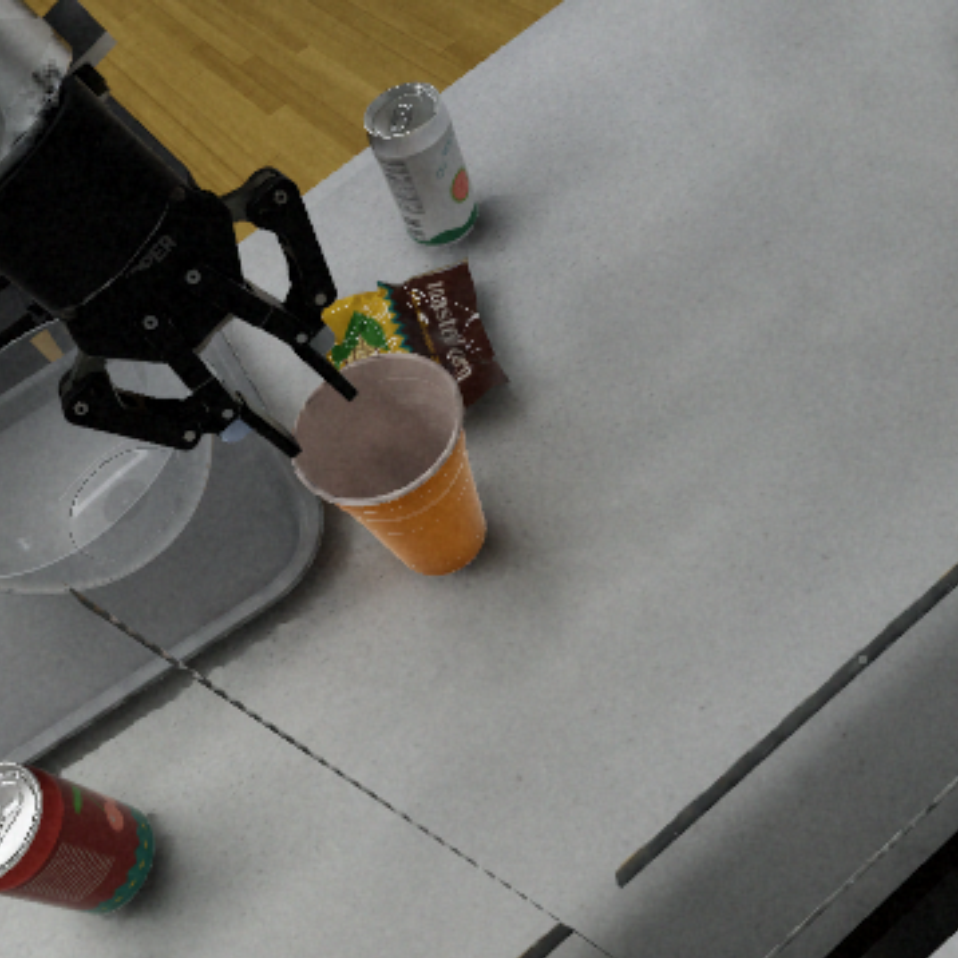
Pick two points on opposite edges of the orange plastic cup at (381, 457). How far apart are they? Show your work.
True span ≈ 11.3 cm
Opposite edges: (364, 358), (400, 558)
Apparent span = √((400 - 364)² + (558 - 358)²) = 203 px
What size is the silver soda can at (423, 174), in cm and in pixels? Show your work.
True span ≈ 11.4 cm
Opposite edges: (394, 86), (448, 246)
Apparent span = √((448 - 394)² + (246 - 86)²) = 169 px
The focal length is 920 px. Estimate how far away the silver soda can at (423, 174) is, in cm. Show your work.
Depth = focal length × true span / apparent span = 920 × 11.4 / 169 = 62.1 cm
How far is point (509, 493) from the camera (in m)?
0.558
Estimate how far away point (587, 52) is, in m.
0.753
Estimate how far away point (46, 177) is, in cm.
31.4
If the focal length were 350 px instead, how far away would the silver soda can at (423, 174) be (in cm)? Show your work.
Depth = focal length × true span / apparent span = 350 × 11.4 / 169 = 23.6 cm
